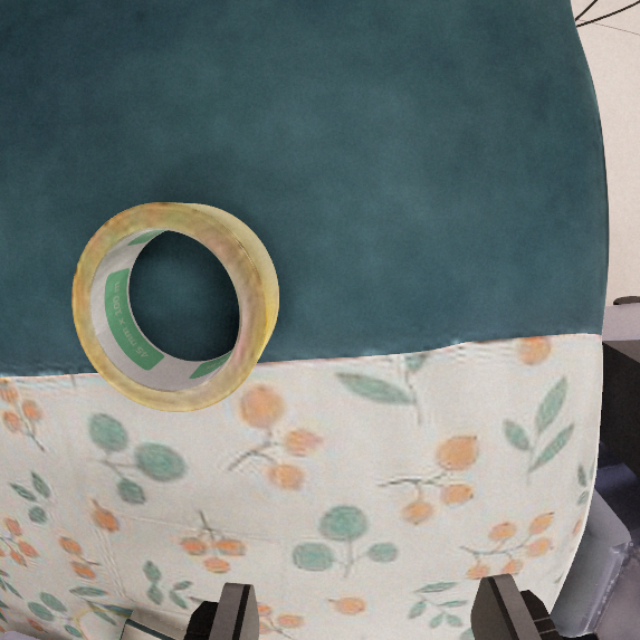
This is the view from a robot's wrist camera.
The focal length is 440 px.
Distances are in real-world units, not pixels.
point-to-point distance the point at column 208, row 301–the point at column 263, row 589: 221 millimetres.
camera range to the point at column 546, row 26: 186 millimetres.
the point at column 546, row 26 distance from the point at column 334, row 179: 158 millimetres.
